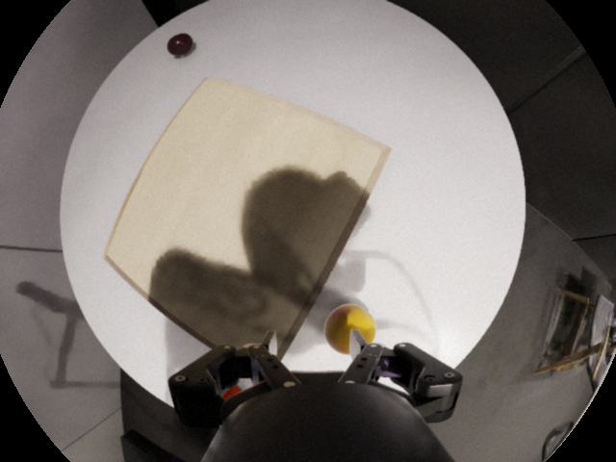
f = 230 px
Operator: What is the depth value of the wooden tray at (263, 225)? No need to be exact.
Robot: 9 in
Operator: Of the dark purple fruit at (180, 42) and the spot at (295, 230), which one is farther from the camera?
Robot: The dark purple fruit at (180, 42)
Operator: Which is further into the scene, the spot at (467, 137) or the spot at (496, 79)?
Robot: The spot at (496, 79)
Operator: Need depth of the spot at (417, 158) from the camera. No need to be exact.
Robot: 12 in
Operator: Any idea how far the wooden tray at (263, 225) is from the spot at (470, 377)? No need to be exact.
Robot: 60 in
Operator: Which is closer: the spot at (151, 368), the spot at (474, 103)?
Robot: The spot at (151, 368)
Operator: What is the true 3D distance from the dark purple fruit at (180, 42) to the spot at (417, 158)? No need to be exact.
Robot: 19 in
Operator: I'd like the distance from the camera to the spot at (470, 377). No need to be exact.
Robot: 37 in
